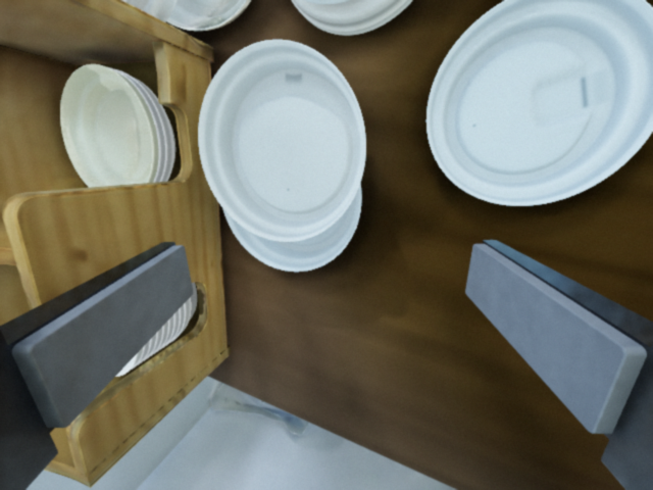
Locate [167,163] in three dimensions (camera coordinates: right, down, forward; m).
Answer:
(-0.102, -0.052, 0.181)

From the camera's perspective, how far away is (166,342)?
20.8 cm

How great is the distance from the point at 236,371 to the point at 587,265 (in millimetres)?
252

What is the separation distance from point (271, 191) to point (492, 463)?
0.728 ft

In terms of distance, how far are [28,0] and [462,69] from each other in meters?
0.179

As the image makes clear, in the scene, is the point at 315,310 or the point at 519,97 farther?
the point at 315,310

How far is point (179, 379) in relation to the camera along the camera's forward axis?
0.623 feet

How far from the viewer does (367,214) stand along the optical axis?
0.546 feet

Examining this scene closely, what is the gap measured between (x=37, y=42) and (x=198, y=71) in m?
0.088

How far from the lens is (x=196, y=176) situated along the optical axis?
17.6 cm

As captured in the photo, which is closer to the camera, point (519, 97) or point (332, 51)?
point (519, 97)

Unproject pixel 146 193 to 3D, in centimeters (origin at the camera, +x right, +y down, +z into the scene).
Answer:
(-9.4, -2.7, 14.7)

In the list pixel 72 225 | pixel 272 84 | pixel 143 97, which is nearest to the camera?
pixel 72 225

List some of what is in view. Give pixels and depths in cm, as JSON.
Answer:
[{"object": "white lid", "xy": [268, 154], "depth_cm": 15.3}]

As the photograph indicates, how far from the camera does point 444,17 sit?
129 mm

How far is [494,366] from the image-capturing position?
0.541ft

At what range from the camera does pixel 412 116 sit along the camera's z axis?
0.474ft

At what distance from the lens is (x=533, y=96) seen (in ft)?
0.406
